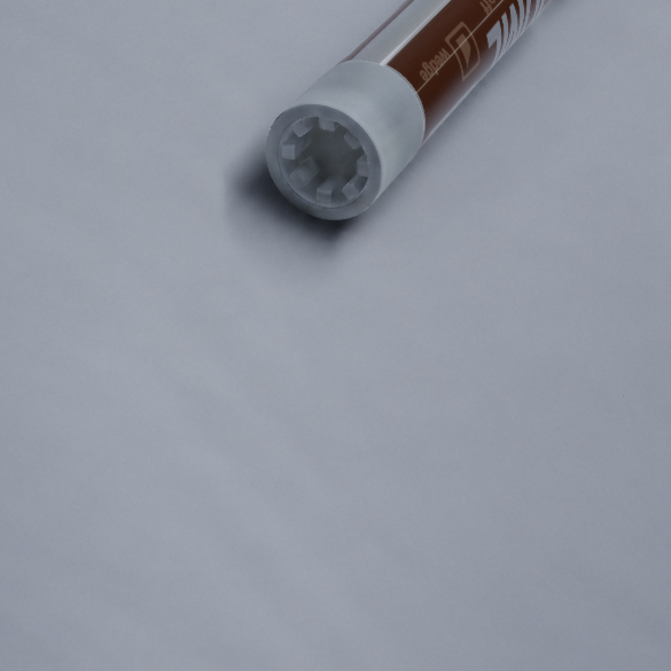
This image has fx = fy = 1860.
How much further away from here is the brown marker at (366, 117) than point (248, 570)? I need it in metres.
=> 0.043 m.
Check whether the distance from the camera to point (162, 363) is below 0.5 m. Write 1 for yes and 0 for no.
=> 1
Checking: how far is point (94, 547) from my camera right now? I need it in metres.
=> 0.208 m.
I'd like the distance from the camera to point (149, 460). I need it in metres.
=> 0.221 m.
How far away from the viewer does point (124, 634) sit? I need it in metres.
=> 0.201 m.
Could you estimate how far point (547, 168) is from the camera? I need it in metres.
=> 0.303 m.
